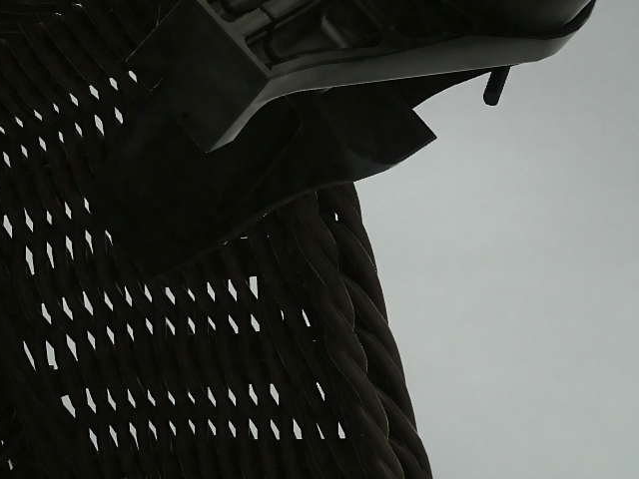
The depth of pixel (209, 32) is forty-seven centimetres.
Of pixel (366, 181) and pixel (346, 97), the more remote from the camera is pixel (366, 181).
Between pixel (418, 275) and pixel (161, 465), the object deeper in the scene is pixel (418, 275).
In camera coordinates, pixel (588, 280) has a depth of seventy-seven centimetres.
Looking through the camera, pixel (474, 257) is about seventy-eight centimetres away.
